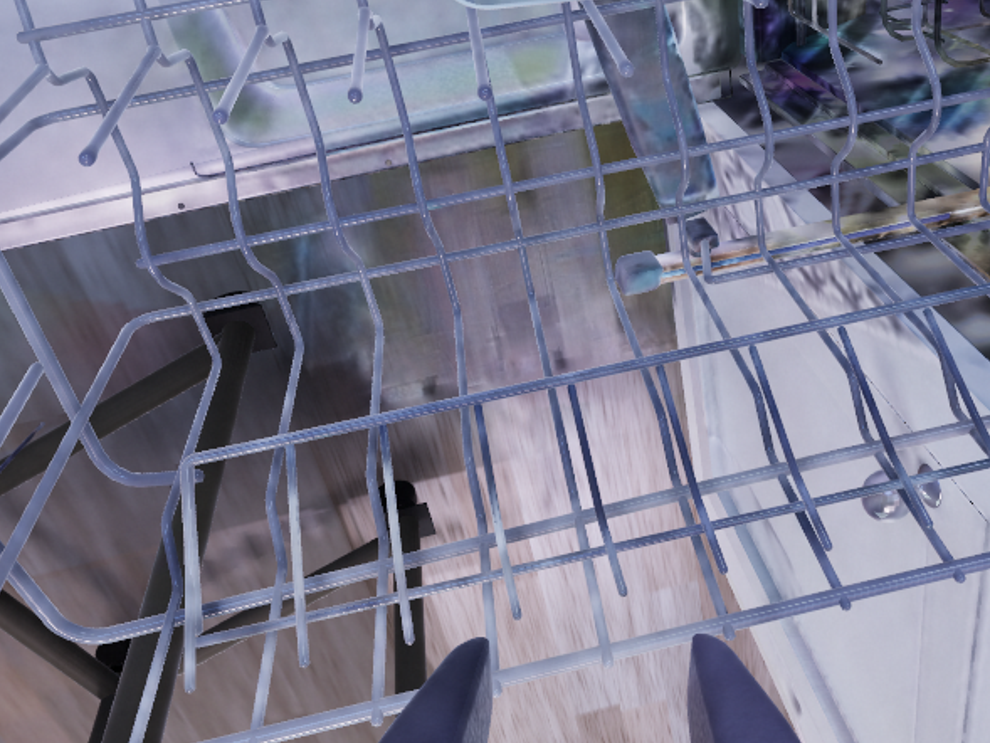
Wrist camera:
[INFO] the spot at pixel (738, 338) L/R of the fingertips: right
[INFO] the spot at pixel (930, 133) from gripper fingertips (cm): 29
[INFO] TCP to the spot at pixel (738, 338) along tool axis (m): 0.17
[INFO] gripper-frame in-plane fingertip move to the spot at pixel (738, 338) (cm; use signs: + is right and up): (4, -4)
